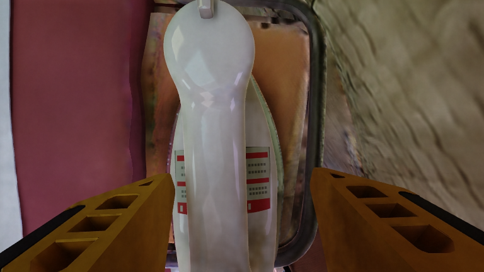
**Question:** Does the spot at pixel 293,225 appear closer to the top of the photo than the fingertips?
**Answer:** No.

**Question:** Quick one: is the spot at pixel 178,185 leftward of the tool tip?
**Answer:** yes

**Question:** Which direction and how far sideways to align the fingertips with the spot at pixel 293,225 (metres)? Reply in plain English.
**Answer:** The side offset from the fingertips to the spot at pixel 293,225 works out to 0.057 m right.

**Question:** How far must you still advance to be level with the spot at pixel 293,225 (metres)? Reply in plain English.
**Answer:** To be level with the spot at pixel 293,225, the gripper must still advance 0.047 m.

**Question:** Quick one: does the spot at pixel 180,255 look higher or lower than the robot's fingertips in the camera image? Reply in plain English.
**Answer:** The spot at pixel 180,255 is lower in the camera image.

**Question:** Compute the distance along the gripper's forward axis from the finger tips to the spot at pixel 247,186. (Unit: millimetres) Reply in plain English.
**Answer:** Ignoring sideways offset, the spot at pixel 247,186 is ahead of the fingertips along the approach axis by 29 mm.

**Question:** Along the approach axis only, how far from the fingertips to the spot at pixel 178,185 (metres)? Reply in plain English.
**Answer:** In the pointing direction, the distance still to close between the jaws and the spot at pixel 178,185 is 0.032 m.

